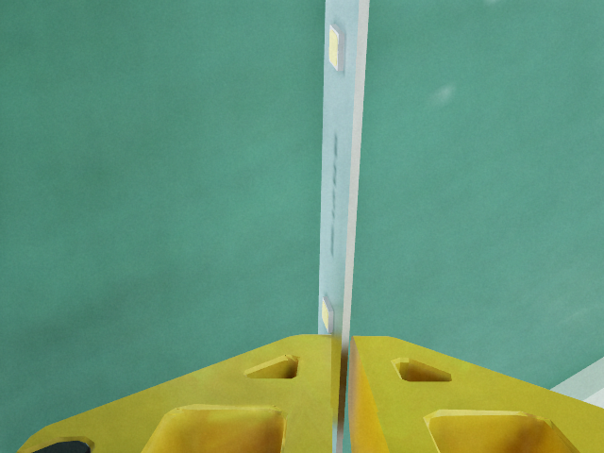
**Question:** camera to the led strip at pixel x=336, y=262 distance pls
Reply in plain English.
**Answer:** Looks like 0.074 m.

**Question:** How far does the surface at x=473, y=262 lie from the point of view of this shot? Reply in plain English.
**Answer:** 0.165 m from the camera.

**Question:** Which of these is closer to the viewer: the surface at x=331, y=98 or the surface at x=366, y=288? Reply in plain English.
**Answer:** Going with the surface at x=331, y=98.

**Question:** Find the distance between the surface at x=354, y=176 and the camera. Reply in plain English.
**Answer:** It's about 0.064 m away.

